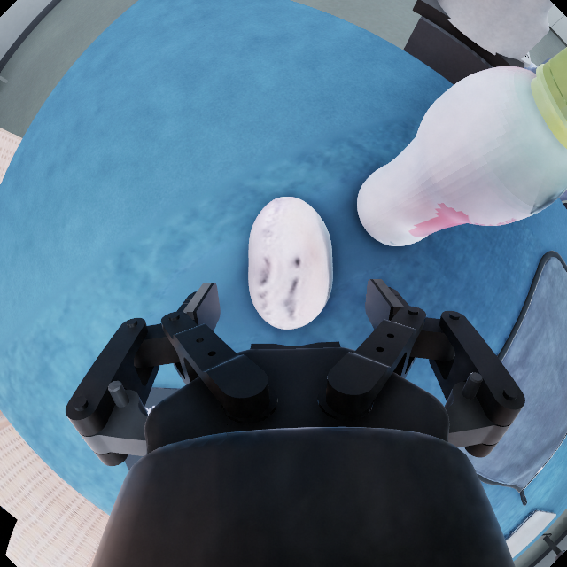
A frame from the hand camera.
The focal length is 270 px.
the spot at pixel [131, 31] depth estimate - 0.201m
closer to camera (the spot at pixel [525, 466] vs the spot at pixel [239, 414]) - the spot at pixel [239, 414]
farther of the spot at pixel [392, 143] and the spot at pixel [203, 365] - the spot at pixel [392, 143]
distance camera to the spot at pixel [384, 206] - 0.159m
the spot at pixel [283, 112] camera depth - 0.206m
dist the spot at pixel [283, 112] to the spot at pixel [239, 414] - 0.236m
